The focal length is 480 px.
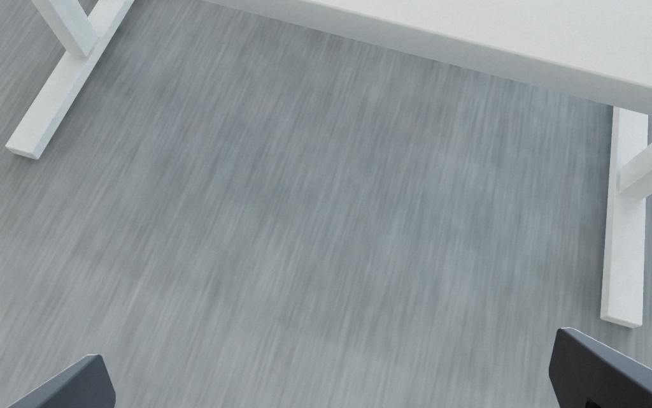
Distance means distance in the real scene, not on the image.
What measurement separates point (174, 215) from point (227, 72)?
0.391m

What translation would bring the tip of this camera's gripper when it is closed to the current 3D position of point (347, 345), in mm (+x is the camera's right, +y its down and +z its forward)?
(41, 241, 824)

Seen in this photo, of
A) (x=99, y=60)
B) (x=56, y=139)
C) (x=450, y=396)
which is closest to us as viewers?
(x=450, y=396)

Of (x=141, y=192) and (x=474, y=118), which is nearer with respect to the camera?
(x=141, y=192)

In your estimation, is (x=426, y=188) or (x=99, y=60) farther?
(x=99, y=60)

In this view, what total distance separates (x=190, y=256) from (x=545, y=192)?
79.0cm

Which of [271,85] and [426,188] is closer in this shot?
[426,188]

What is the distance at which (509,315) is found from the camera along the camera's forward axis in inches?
37.73

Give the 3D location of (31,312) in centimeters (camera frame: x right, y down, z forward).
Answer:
(-58.6, 21.6, 94.7)

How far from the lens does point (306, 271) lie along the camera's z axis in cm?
98.8

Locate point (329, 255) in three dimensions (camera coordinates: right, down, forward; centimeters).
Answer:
(0.7, 10.9, 100.2)

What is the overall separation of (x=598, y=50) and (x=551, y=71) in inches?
1.23

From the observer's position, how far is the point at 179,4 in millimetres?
1270

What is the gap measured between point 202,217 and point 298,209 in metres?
0.209

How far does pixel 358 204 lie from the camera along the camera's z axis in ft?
3.441

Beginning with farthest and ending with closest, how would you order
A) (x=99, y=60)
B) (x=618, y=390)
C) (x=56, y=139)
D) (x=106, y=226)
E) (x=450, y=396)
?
(x=99, y=60)
(x=56, y=139)
(x=106, y=226)
(x=450, y=396)
(x=618, y=390)

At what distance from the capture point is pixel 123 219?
102.8 cm

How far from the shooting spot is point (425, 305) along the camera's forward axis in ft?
3.164

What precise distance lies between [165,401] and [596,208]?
3.218 feet

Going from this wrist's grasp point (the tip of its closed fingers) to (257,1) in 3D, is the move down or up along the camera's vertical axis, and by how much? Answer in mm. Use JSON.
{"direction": "up", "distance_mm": 175}

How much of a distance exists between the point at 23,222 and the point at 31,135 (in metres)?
0.201

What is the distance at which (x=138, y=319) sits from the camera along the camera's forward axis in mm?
945

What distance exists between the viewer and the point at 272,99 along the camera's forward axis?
115.5cm

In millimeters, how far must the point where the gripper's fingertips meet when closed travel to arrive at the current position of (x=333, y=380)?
853

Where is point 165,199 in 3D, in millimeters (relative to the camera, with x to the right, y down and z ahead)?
(-352, -9, 1047)

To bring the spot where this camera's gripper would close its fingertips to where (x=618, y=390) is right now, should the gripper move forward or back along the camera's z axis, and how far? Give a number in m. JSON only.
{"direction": "back", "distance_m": 0.024}

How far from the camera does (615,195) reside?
3.393 ft
